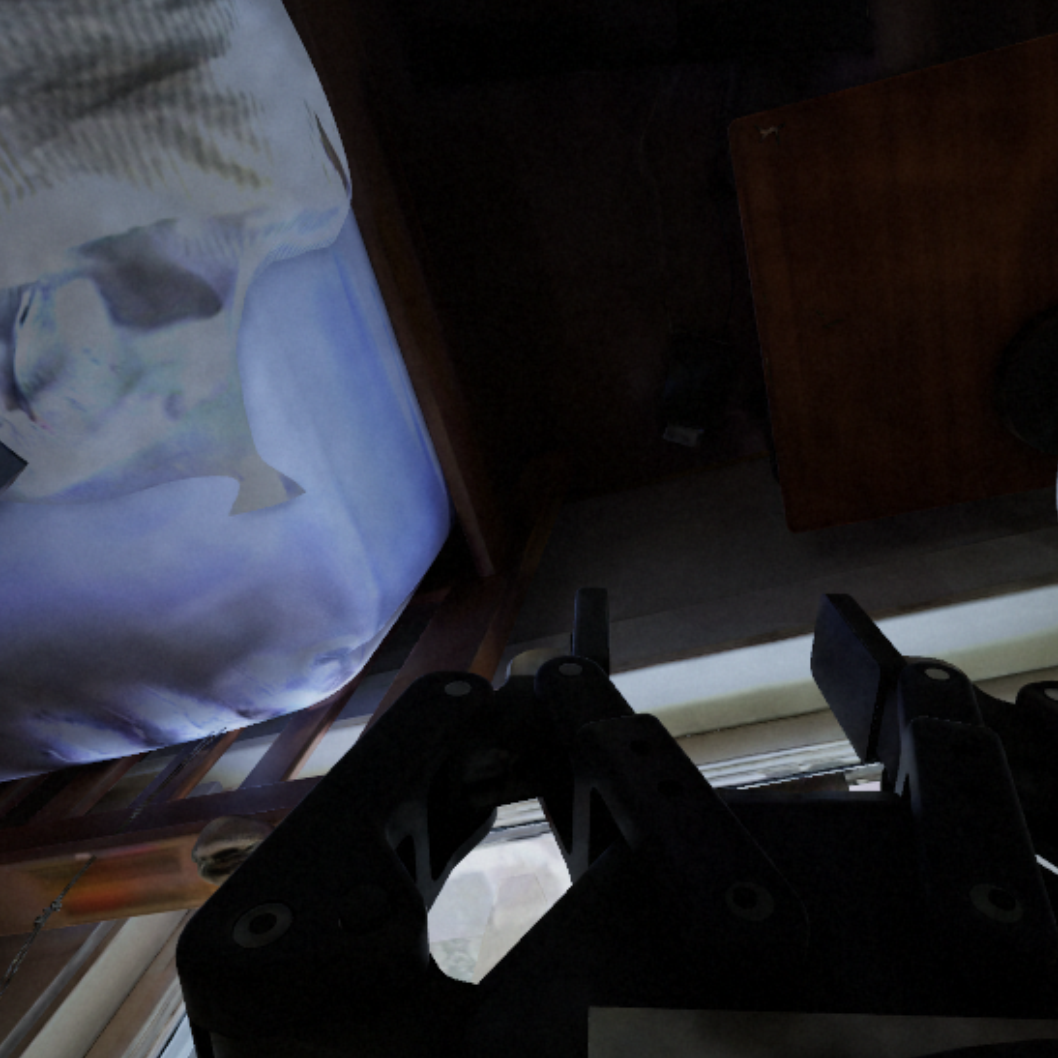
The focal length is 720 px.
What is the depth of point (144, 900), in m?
0.51
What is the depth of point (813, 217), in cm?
67.6
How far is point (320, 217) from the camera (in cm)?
53.5
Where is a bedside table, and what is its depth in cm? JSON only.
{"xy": [1004, 190], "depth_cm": 65.8}
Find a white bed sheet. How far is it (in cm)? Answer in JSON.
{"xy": [101, 619], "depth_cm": 55.7}
